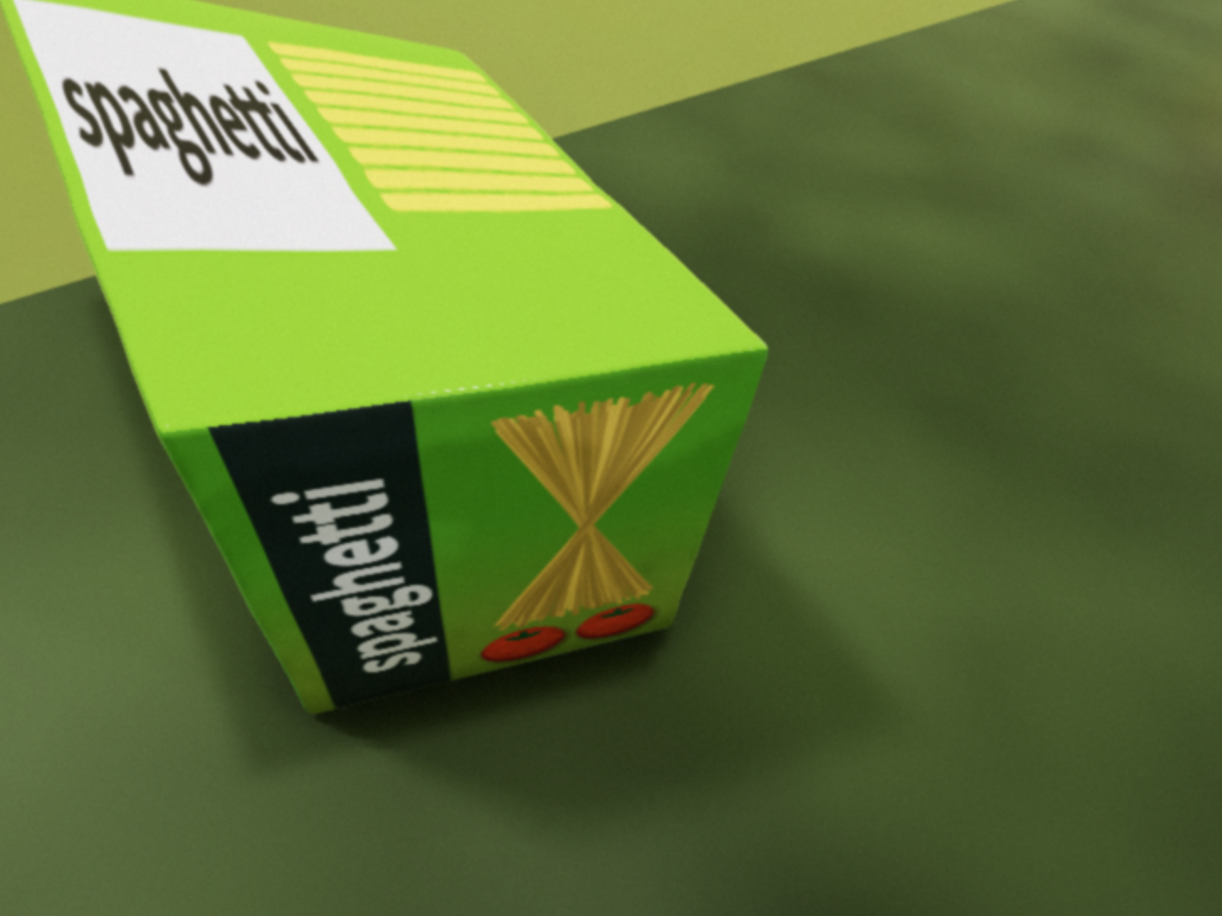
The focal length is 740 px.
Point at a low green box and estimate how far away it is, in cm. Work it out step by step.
Position in the image: (357, 222)
Edges: (131, 370), (602, 191)
Size in pixels = √((602 − 131)² + (370 − 191)²) = 504 px
Physical size ≈ 5.6 cm
Distance = focal length × physical size / size in pixels = 740 × 5.6 / 504 = 8.2 cm
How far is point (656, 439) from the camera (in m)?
0.08
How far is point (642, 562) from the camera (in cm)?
10.4
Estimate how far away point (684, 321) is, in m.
0.08
